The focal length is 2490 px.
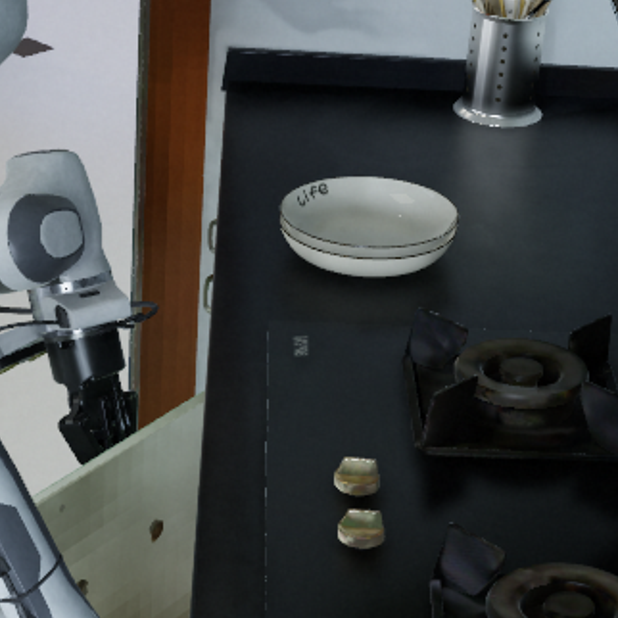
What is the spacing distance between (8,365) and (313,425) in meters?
0.32

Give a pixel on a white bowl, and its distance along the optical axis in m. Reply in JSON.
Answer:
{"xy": [342, 225], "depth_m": 2.844}

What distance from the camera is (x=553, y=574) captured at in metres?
2.12

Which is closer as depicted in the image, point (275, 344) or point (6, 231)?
point (6, 231)

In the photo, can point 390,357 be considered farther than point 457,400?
Yes

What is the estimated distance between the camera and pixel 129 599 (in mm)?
2574

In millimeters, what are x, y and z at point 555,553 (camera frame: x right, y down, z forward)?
(223, 221, 2250)

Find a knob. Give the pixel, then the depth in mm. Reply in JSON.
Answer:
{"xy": [352, 476], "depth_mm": 2318}

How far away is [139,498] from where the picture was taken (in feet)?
8.30

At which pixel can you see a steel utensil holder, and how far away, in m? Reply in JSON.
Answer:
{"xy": [507, 98], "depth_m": 3.190}

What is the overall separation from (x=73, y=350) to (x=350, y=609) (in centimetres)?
48.7

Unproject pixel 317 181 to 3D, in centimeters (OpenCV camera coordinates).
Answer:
(1.0, -14.7, 287.2)

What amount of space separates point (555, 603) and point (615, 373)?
1.782ft

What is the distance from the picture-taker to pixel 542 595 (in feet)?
6.94

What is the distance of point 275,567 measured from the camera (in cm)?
220.4

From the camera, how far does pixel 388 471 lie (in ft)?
7.77

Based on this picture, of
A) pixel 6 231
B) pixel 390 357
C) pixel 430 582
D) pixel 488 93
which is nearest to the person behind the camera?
pixel 430 582

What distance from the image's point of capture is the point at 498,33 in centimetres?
315.7

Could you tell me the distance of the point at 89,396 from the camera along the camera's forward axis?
2.50 m

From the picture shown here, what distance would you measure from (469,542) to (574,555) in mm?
149
